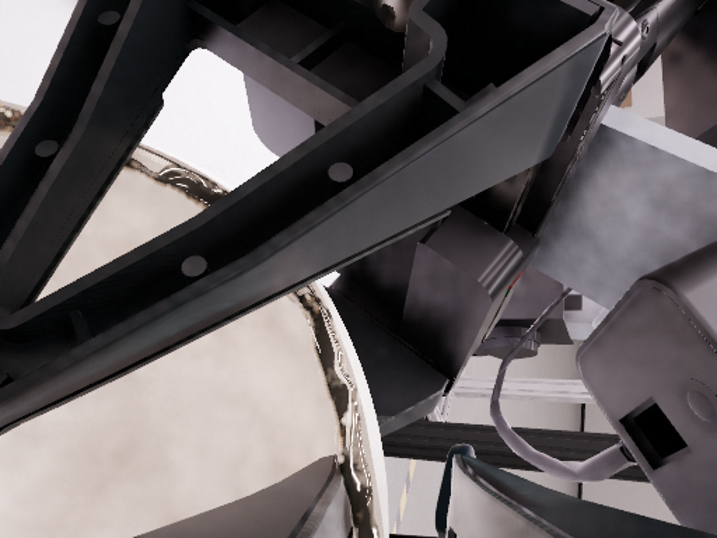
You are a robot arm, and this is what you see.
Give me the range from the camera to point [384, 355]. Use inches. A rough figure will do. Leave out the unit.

7

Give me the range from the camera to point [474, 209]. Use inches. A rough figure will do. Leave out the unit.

5

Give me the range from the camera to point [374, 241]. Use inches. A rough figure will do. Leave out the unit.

3

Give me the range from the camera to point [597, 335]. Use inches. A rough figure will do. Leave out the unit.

5

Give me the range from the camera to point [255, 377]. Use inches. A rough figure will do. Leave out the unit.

5

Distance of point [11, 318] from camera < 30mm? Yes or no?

no

